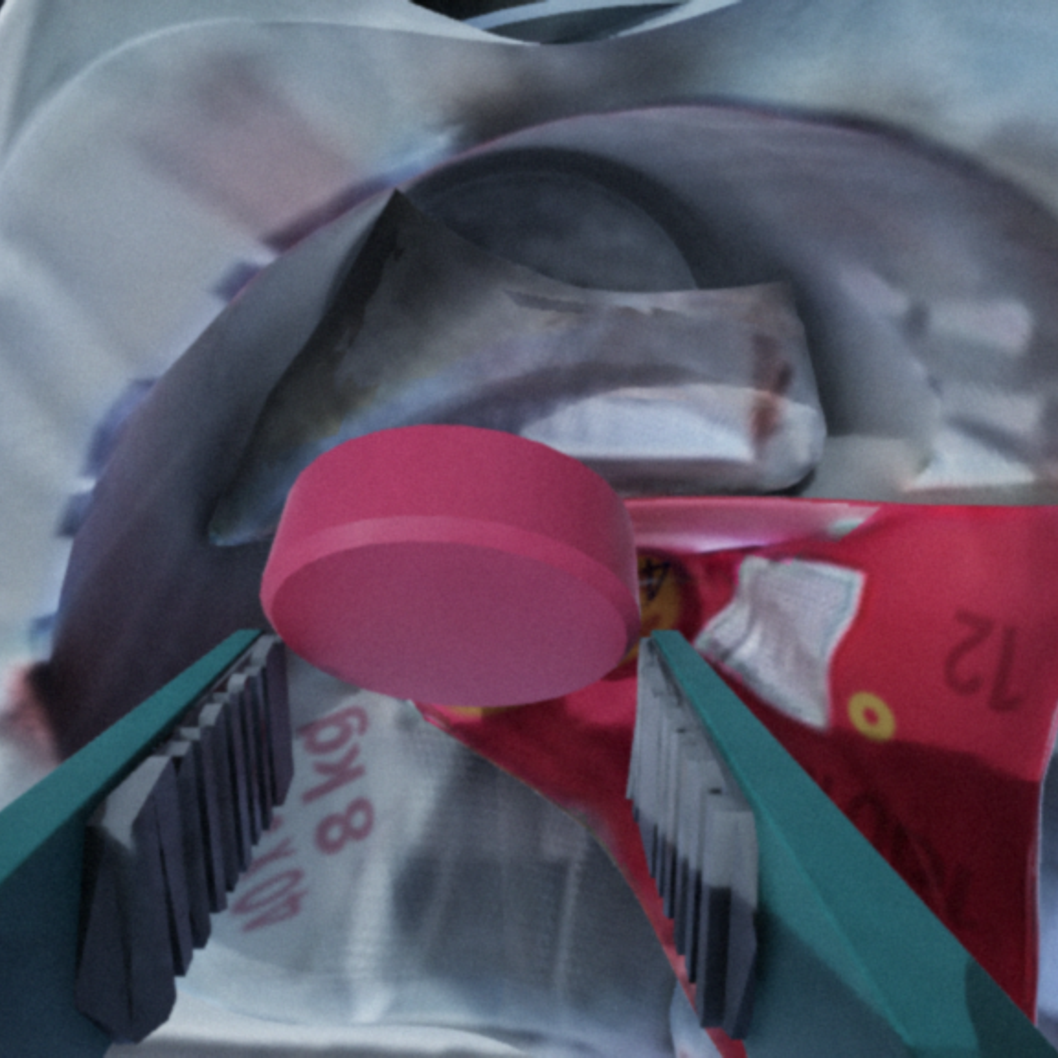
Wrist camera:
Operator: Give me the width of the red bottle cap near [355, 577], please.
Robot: Approx. 0.05 meters
